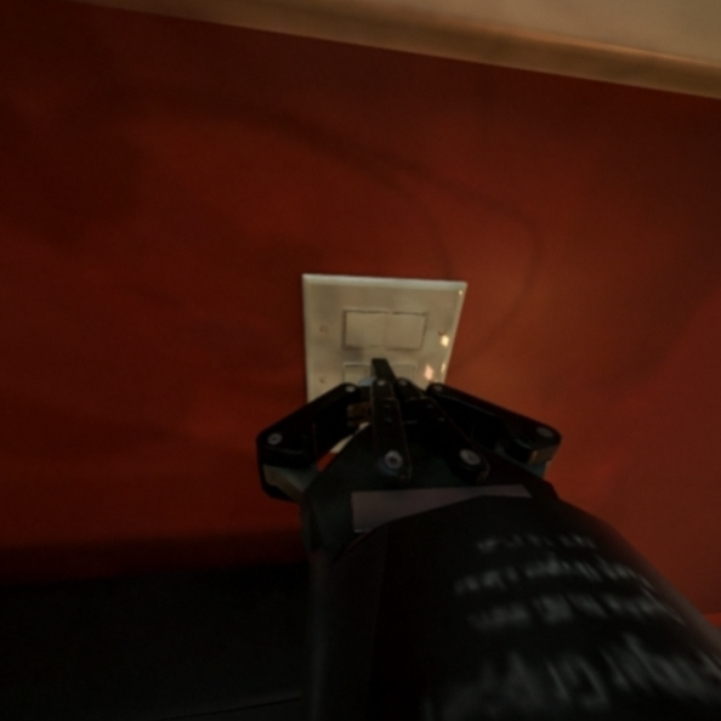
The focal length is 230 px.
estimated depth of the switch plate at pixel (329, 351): 0.18 m.
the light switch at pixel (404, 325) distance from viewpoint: 0.17 m.
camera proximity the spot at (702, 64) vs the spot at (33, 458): The spot at (702, 64).
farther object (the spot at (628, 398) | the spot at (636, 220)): The spot at (628, 398).
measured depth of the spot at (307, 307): 0.17 m.
